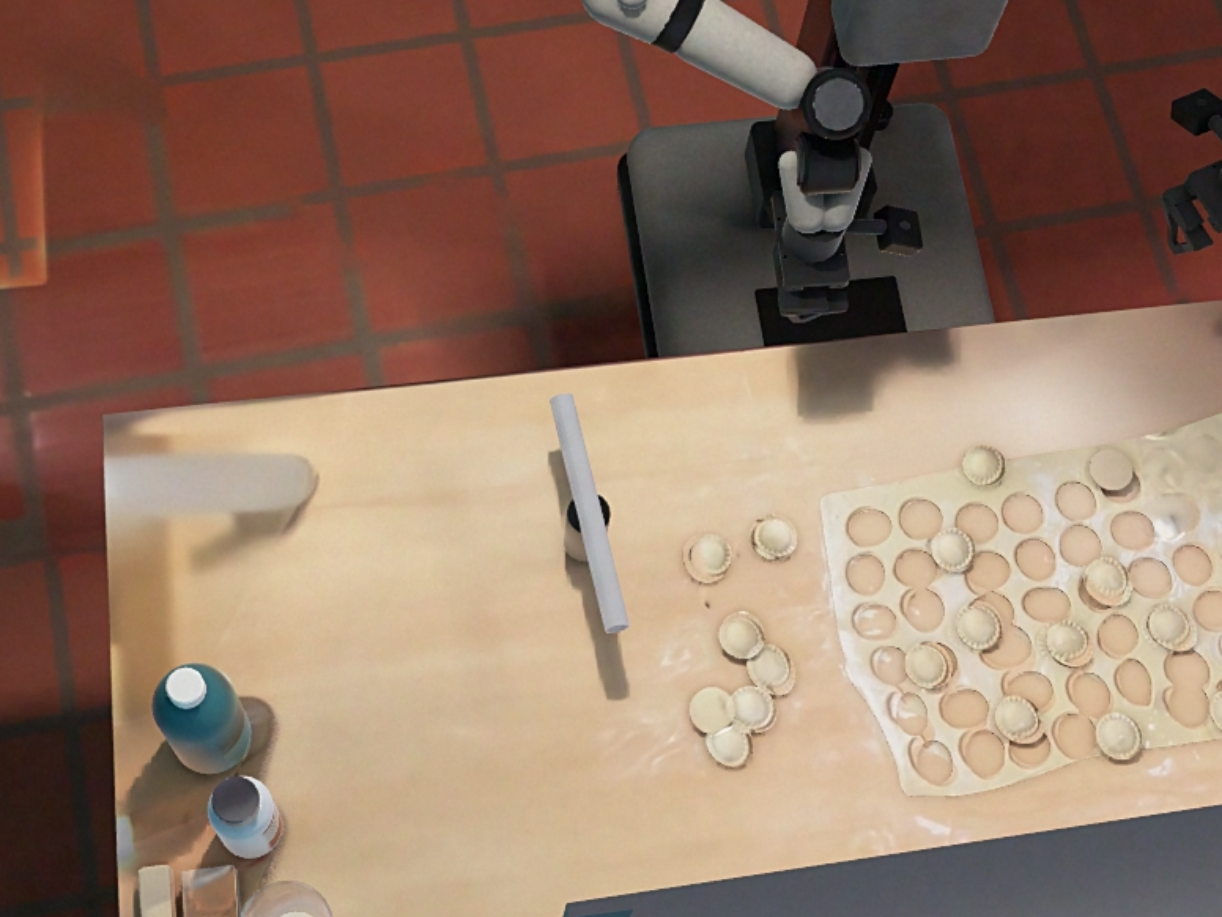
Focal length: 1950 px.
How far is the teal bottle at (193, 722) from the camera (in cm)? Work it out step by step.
Real size ≈ 7.6 cm
Edges: (166, 740), (237, 695)
Apparent size = √((237 − 166)² + (740 − 695)²) = 84 px
Depth = focal length × real size / apparent size = 1950 × 7.6 / 84 = 176.4 cm
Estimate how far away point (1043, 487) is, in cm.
204.5
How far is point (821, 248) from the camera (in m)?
1.861
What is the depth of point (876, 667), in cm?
196.4
